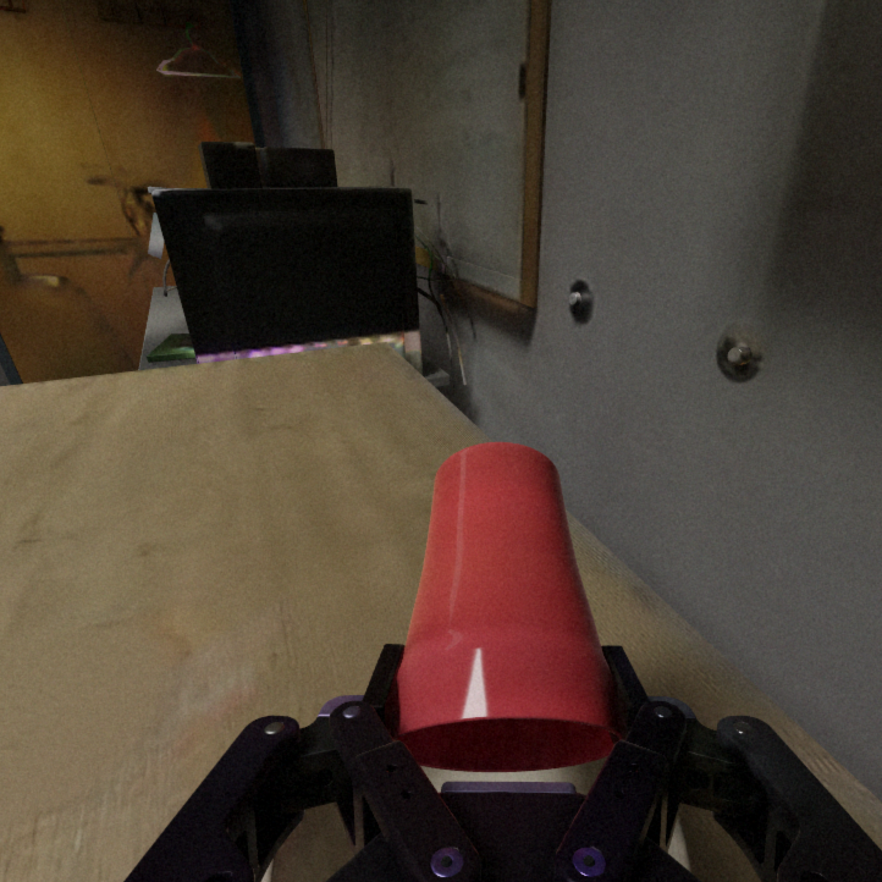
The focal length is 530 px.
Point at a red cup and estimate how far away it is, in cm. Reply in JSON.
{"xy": [539, 652], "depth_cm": 15.1}
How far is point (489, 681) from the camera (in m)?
0.14
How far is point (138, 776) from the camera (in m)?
0.28
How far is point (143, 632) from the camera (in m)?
0.37
